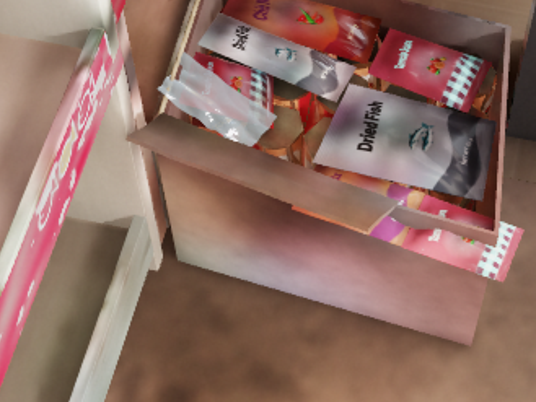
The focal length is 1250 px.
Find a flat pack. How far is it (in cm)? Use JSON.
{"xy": [450, 153], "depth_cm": 110.5}
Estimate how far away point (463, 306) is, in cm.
117.0
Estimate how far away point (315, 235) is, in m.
1.139
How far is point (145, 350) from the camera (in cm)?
122.2
